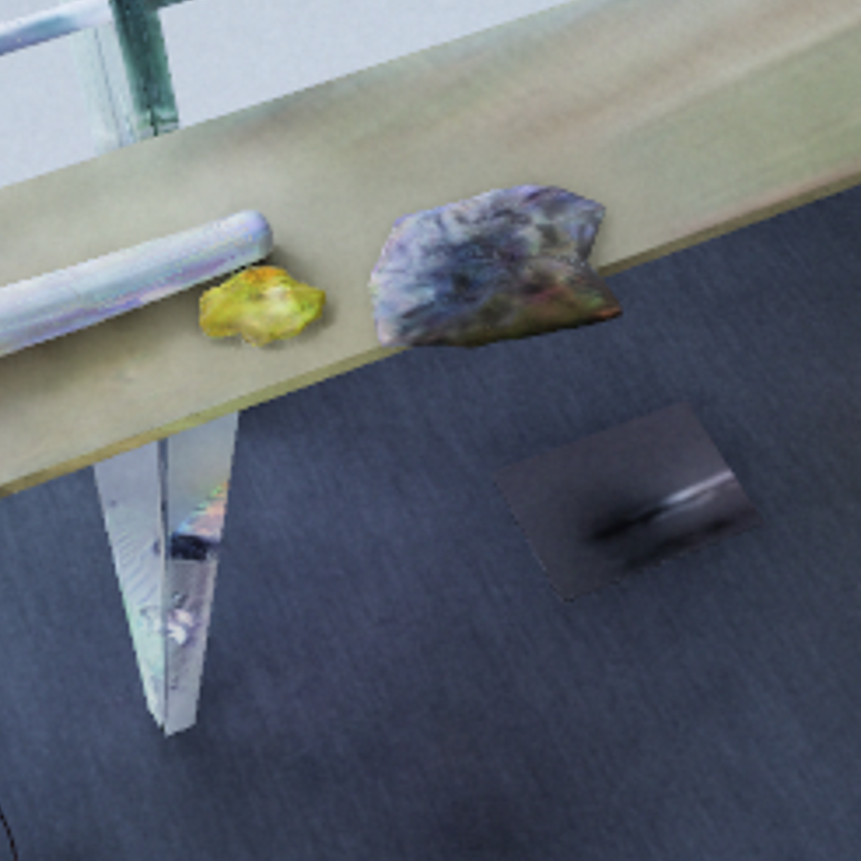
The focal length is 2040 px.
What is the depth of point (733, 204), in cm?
264.3
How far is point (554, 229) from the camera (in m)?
2.605
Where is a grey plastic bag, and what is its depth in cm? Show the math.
Position in the image: (544, 267)
Opposite edges: (371, 290), (591, 249)
Apparent size = sqrt((591 - 371)**2 + (290 - 249)**2) = 224 px
Actual size ~ 28.3 cm
Distance = focal length * actual size / apparent size = 2040 * 28.3 / 224 = 257.7 cm
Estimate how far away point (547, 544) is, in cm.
315.9
